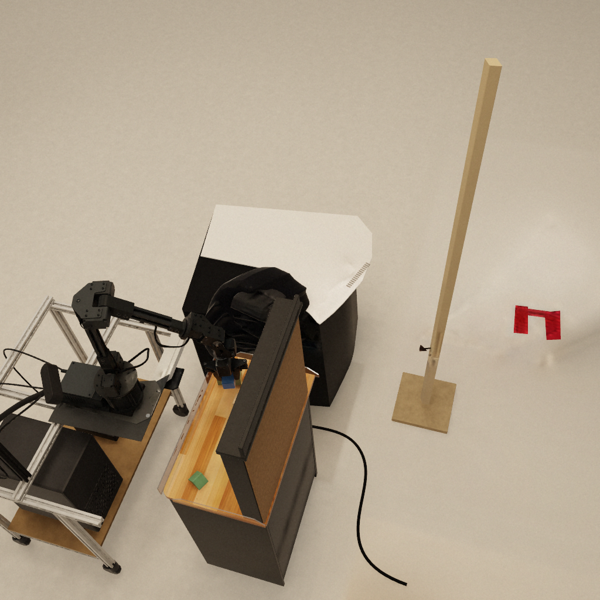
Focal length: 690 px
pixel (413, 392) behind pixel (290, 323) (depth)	3ft
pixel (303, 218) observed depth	7ft
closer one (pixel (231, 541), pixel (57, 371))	Pixel (57, 371)
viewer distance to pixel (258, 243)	7ft
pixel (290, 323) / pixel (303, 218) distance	3ft
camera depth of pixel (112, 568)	6ft
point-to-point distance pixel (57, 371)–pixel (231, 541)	2ft
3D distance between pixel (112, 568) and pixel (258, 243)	3ft
